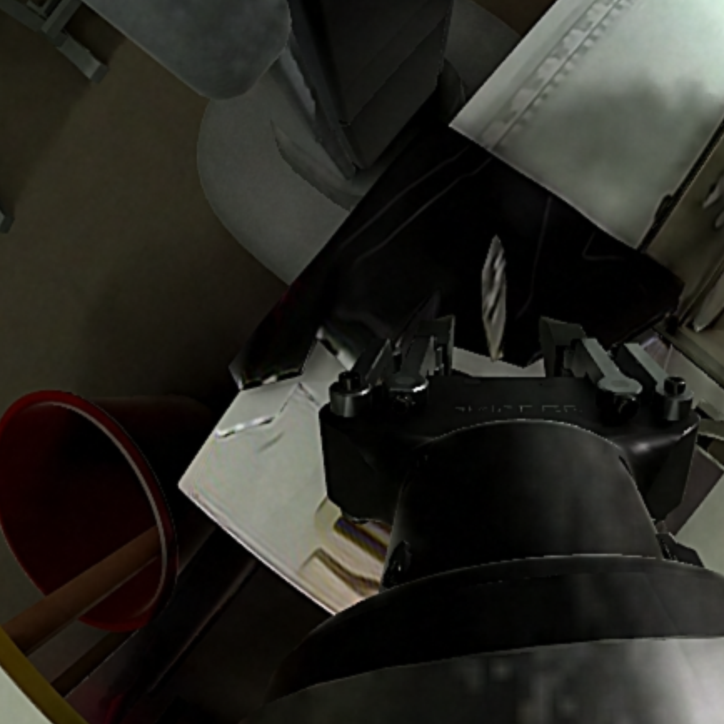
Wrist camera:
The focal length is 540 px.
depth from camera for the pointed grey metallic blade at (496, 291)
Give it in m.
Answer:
0.245 m
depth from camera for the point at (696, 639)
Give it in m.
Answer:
0.031 m
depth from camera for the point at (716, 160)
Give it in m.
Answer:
0.232 m
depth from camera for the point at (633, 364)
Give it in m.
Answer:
0.133 m
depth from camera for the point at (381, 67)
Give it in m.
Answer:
0.382 m
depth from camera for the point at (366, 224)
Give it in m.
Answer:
0.263 m
